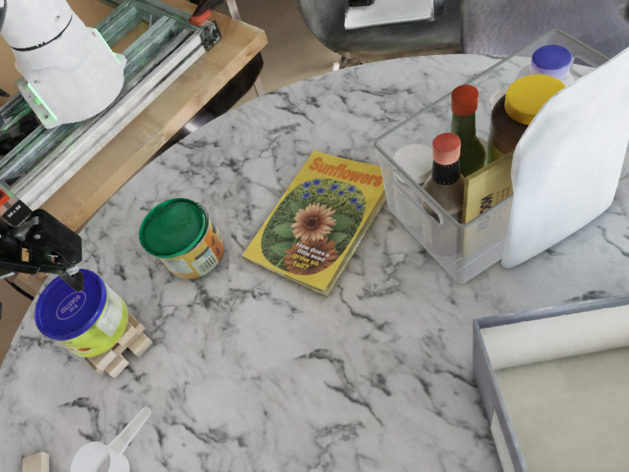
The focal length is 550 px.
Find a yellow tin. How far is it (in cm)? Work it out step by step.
Location: (102, 331)
Edges: (75, 354), (122, 299)
Size in the image = √((122 − 75)² + (354 − 299)²) = 72 px
True size ≈ 8.1 cm
Depth = focal length × true size / size in the image = 550 × 8.1 / 72 = 61.9 cm
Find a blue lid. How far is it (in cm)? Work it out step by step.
Location: (83, 306)
Edges: (41, 333), (99, 276)
Size in the image = √((99 − 41)² + (333 − 276)²) = 81 px
True size ≈ 8.6 cm
Depth = focal length × true size / size in the image = 550 × 8.6 / 81 = 58.4 cm
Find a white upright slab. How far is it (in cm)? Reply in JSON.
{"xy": [564, 157], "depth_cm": 50.5}
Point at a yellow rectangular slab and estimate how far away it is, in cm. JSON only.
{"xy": [314, 219], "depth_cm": 71.2}
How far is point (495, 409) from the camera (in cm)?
47.6
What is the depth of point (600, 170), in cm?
55.8
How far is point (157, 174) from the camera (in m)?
0.85
